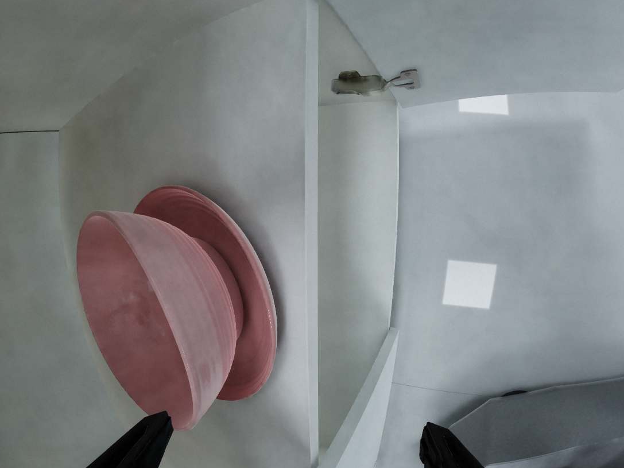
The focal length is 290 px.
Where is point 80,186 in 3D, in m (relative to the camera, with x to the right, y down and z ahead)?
(-0.338, -0.072, 0.317)

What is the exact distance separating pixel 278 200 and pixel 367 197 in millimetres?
294

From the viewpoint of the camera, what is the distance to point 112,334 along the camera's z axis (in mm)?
188

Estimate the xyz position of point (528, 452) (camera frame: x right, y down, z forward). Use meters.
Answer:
(0.350, 0.352, 0.266)

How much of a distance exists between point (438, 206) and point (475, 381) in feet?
1.34

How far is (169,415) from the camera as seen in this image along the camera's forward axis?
15.4cm

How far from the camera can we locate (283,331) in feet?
0.60

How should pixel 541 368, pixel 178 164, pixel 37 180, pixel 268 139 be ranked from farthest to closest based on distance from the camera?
pixel 541 368 → pixel 37 180 → pixel 178 164 → pixel 268 139

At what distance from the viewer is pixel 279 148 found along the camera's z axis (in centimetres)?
16.2

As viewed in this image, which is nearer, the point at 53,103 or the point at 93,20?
the point at 93,20

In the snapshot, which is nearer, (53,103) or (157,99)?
(157,99)

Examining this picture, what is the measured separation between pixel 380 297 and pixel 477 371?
1.080 feet

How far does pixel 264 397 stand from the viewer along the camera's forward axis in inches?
8.06

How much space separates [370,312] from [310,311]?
1.047 ft

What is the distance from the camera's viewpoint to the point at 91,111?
10.99 inches

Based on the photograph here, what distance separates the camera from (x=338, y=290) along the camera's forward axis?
1.599 ft

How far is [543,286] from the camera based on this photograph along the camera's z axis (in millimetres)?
429

